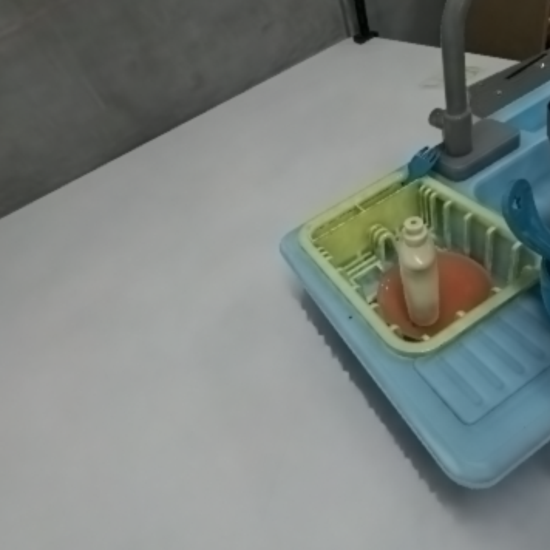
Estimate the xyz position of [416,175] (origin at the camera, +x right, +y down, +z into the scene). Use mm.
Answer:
(143, -99, 363)

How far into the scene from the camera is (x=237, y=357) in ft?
1.464

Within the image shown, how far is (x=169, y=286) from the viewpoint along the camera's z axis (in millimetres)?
573

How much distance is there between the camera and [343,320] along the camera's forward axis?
11.74 inches

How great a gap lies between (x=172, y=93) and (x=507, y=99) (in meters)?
0.711

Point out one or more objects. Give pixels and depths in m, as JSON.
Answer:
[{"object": "blue utensil", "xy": [530, 234], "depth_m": 0.219}, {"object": "yellow green drainer basket", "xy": [359, 230], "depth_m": 0.368}, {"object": "cream bottle", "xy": [420, 278], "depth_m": 0.284}]

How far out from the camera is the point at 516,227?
21.5 cm

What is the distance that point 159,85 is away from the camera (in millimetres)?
913

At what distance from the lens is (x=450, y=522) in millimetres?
276

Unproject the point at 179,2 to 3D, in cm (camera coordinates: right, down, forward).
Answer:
(-18.2, -57.9, 83.7)

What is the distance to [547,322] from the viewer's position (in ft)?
0.762

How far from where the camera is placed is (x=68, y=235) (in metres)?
0.781

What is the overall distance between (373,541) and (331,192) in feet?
1.416
